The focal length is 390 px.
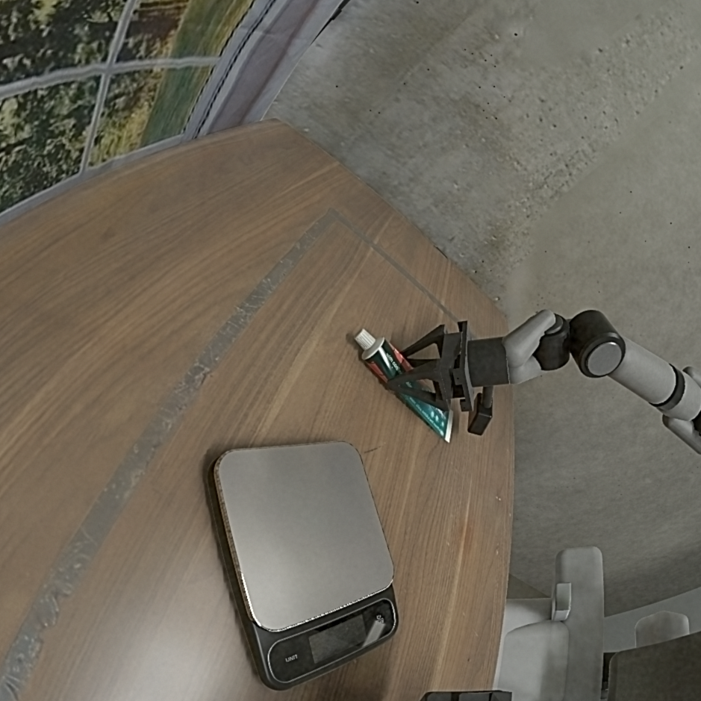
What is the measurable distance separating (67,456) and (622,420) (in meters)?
1.323

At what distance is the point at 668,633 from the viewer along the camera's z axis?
0.371 meters

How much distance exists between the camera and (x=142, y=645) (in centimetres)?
18.3

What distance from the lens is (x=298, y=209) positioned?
59.2 centimetres

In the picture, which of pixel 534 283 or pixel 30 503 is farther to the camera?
pixel 534 283

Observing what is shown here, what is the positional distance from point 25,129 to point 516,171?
833 mm

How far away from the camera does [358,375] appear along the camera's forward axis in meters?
0.467

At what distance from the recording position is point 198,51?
0.360 m

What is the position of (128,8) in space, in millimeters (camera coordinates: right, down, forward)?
(-199, -321, 218)

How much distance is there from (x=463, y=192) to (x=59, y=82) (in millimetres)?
765

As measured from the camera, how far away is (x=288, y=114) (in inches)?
30.31

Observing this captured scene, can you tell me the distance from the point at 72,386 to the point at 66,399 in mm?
13

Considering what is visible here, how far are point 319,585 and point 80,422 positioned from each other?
0.224 meters

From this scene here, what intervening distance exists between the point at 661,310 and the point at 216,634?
3.626 ft

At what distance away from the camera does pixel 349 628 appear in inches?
10.33

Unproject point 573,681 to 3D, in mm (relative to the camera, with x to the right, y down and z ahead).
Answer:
(402, 572, 423)

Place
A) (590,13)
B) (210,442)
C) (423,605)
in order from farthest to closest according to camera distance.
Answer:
(590,13) → (423,605) → (210,442)

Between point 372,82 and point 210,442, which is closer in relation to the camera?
point 210,442

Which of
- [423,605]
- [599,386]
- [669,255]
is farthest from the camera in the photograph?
[599,386]

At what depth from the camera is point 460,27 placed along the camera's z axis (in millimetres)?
569

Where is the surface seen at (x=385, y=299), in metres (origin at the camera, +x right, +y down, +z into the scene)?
(0.055, -0.079, 0.600)

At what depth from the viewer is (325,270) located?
0.543m

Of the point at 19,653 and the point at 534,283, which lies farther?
the point at 534,283
